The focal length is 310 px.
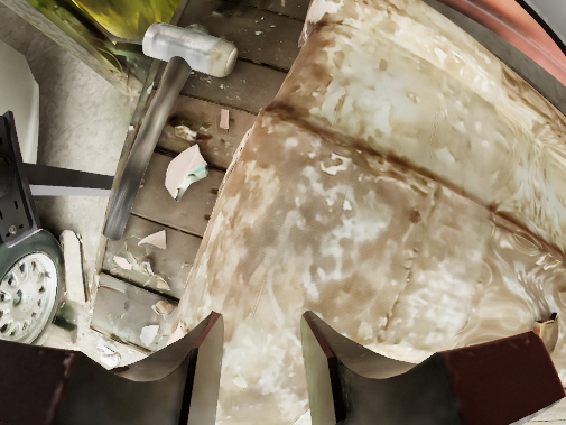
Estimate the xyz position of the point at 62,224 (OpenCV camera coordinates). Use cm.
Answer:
(-93.0, 4.0, 110.0)

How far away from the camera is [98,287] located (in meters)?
0.385

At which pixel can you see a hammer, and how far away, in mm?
(195, 55), 342 mm

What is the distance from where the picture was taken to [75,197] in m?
1.098

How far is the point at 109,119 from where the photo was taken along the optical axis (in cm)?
109.0

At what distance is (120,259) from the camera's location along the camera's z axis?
0.382 meters

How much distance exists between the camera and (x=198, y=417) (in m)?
0.079

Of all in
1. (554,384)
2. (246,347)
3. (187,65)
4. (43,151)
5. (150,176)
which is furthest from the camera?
(43,151)

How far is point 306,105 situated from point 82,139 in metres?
1.242

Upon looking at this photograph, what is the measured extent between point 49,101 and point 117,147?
45.5 cm

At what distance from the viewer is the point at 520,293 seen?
0.657 feet

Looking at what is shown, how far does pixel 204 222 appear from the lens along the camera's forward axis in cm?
39.5

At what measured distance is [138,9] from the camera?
570 millimetres

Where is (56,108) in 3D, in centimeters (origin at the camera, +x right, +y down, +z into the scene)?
(-97.2, -48.2, 107.4)

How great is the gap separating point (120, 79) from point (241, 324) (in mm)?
1014

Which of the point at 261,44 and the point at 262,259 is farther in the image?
the point at 261,44

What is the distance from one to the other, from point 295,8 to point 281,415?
487 mm

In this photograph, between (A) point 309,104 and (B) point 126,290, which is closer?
(A) point 309,104
